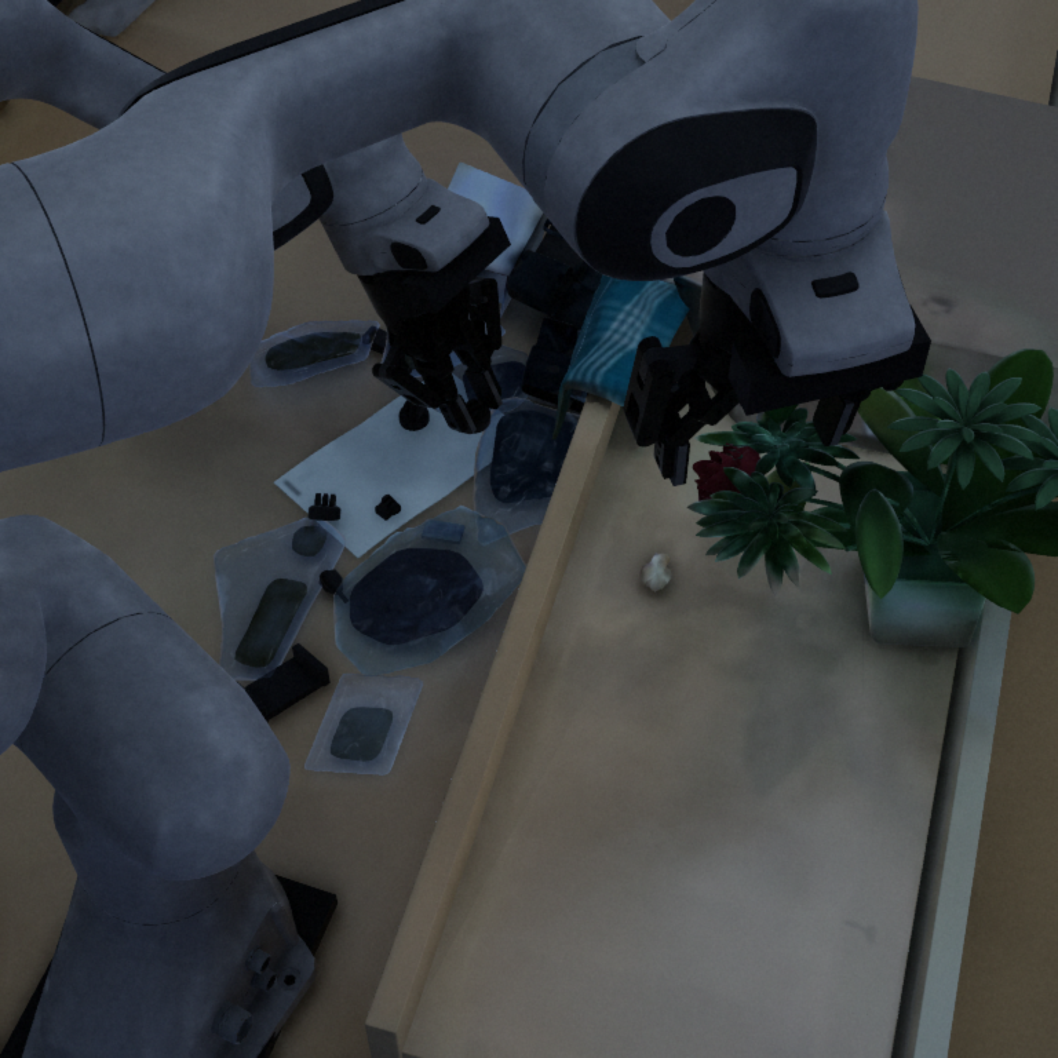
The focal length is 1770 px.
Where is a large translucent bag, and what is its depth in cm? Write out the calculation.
Location: (434, 601)
Endpoints: (341, 651), (506, 527)
Span in the image = √((506 - 341)² + (651 - 527)²) = 206 px
Physical span ≈ 16.6 cm
Depth = focal length · physical span / span in the image = 1770 · 16.6 / 206 = 142.6 cm
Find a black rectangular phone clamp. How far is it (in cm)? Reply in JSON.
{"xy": [294, 686], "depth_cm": 139.1}
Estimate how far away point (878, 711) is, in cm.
109.8
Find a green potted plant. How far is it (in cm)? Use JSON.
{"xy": [960, 529], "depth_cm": 107.4}
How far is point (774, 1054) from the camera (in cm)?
96.7
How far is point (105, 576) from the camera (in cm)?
99.0
